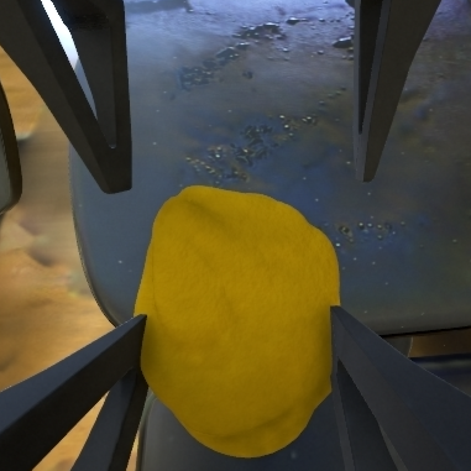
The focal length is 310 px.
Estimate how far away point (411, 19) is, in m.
0.072
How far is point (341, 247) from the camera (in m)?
0.212
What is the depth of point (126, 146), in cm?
11.3
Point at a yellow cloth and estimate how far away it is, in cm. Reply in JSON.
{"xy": [244, 375], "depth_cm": 8.0}
